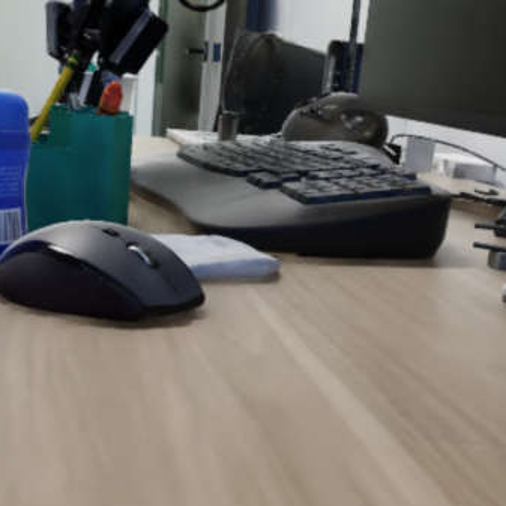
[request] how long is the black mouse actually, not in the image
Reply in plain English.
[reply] It measures roughly 100mm.
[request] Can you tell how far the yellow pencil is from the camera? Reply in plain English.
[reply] The depth is 722mm.
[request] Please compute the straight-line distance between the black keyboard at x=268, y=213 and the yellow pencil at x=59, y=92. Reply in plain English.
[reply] About 203mm apart.
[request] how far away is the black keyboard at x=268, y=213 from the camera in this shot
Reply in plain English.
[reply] Approximately 663mm.
